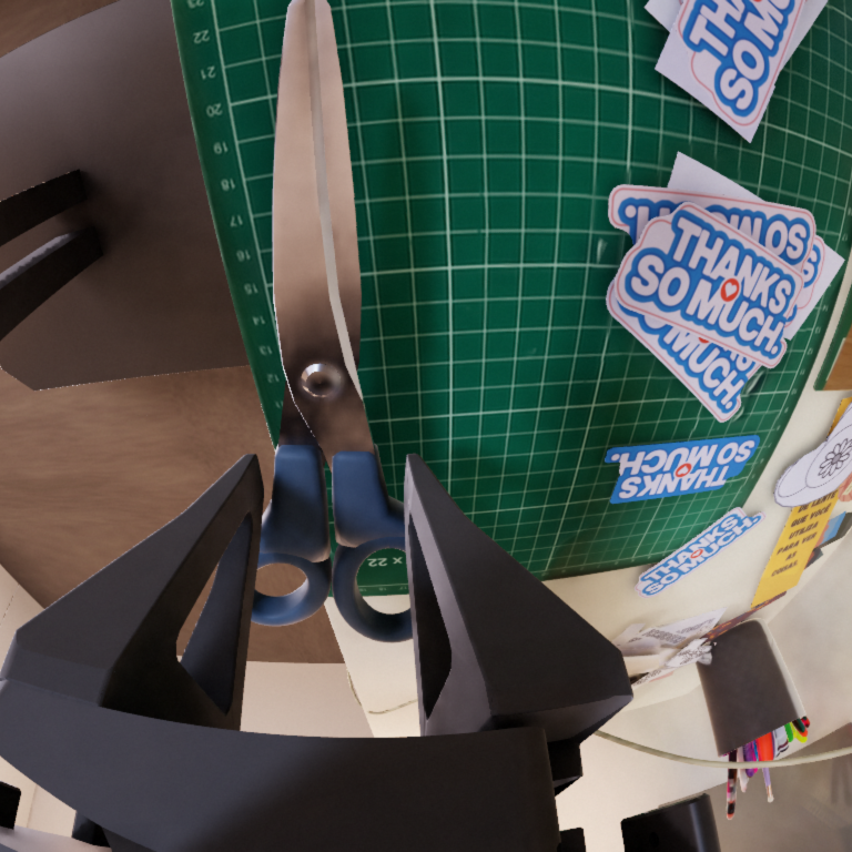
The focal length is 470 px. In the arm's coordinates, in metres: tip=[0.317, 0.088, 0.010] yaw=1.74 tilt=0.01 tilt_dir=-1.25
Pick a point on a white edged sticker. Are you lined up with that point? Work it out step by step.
White edged sticker: at (656, 576)
Where the gripper would land: (339, 395)
Offset right in the image ≈ 0.171 m
Offset up in the image ≈ -0.117 m
Image right, in the arm's axes = (cos(yaw), sin(yaw)) = (cos(1.74), sin(1.74)) = (-0.168, 0.986)
Image up, in the arm's axes = (-sin(yaw), cos(yaw)) = (-0.986, -0.168)
Move = offset right * image right + offset up * image up = 0.171 * (-0.168, 0.986) + (-0.117) * (-0.986, -0.168) = (0.087, 0.188) m
Goal = tip + move = (0.317, 0.088) + (0.087, 0.188) = (0.404, 0.276) m
Length of the move = sqrt(0.087^2 + 0.188^2) = 0.207 m
Lined up (within 0.02 m)? 0.207 >= 0.02, so no
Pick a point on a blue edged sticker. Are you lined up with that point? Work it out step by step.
Blue edged sticker: at (666, 460)
Where the gripper would land: (339, 395)
Offset right in the image ≈ 0.129 m
Offset up in the image ≈ -0.027 m
Image right, in the arm's axes = (cos(yaw), sin(yaw)) = (cos(1.74), sin(1.74)) = (-0.168, 0.986)
Image up, in the arm's axes = (-sin(yaw), cos(yaw)) = (-0.986, -0.168)
Move = offset right * image right + offset up * image up = 0.129 * (-0.168, 0.986) + (-0.027) * (-0.986, -0.168) = (0.005, 0.132) m
Goal = tip + move = (0.317, 0.088) + (0.005, 0.132) = (0.322, 0.220) m
Length of the move = sqrt(0.005^2 + 0.132^2) = 0.132 m
Lined up (within 0.02 m)? 0.132 >= 0.02, so no
